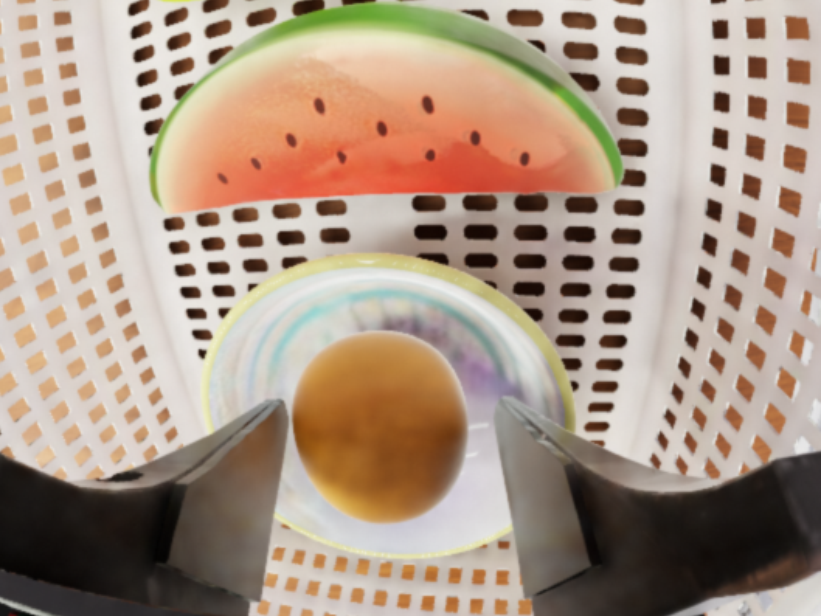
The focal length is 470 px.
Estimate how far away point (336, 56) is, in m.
0.088
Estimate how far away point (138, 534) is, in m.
0.065
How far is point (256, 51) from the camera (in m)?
0.088
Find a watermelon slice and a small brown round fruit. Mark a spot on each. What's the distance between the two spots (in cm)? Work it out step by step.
Watermelon slice: at (447, 96), depth ≈ 9.6 cm
Small brown round fruit: at (377, 388), depth ≈ 12.2 cm
Difference across the image ≈ 7.0 cm
Depth difference = 12.2 - 9.6 = 2.6 cm
Total distance = √(difference across the image² + depth difference²) = √(7.0² + 2.6²) = 7.5 cm
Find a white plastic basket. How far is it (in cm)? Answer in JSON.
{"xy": [674, 252], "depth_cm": 12.9}
